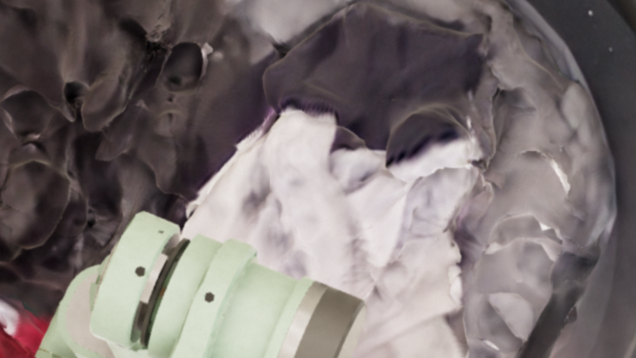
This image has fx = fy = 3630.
**Measure how far the surface at <69, 350> and the crumpled dark purple garment near <422, 106> are from each other. Answer in meters. Format: JSON**
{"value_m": 0.29}

**Judging by depth only, is the surface at <210, 103> nearer to the viewer than the surface at <131, 354>? Format: JSON**
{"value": false}

**what depth is the crumpled dark purple garment near <422, 106> at
Answer in meters. Format: JSON**
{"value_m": 1.98}

**Quick one: depth of the surface at <185, 91>? Answer in meters. Format: JSON**
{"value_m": 2.02}

**How far is the surface at <342, 157> away from the surface at <12, 156>? Answer in meters. Format: JSON**
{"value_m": 0.18}

**What depth does the camera see the surface at <133, 29> at? Answer in meters. Format: JSON**
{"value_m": 2.02}

**Could you work out the distance between the surface at <185, 91> and the surface at <133, 29>? Answer in meters. Format: JSON**
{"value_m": 0.05}

